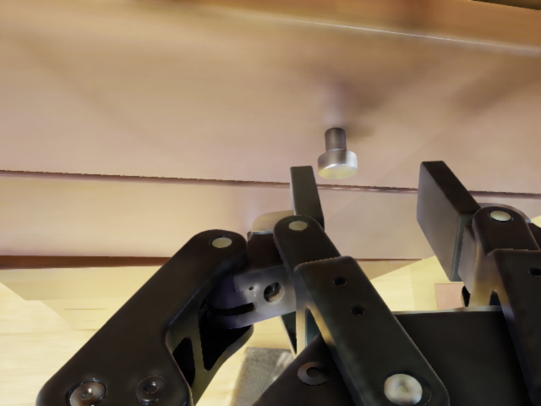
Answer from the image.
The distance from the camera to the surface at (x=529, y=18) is 15.4 centimetres.
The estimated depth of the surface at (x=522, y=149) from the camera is 22.3 centimetres.
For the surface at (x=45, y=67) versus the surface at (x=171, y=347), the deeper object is the surface at (x=45, y=67).
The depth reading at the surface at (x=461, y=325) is 9.5 centimetres.
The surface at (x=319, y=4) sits 13.6 centimetres from the camera.
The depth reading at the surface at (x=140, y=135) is 19.4 centimetres.
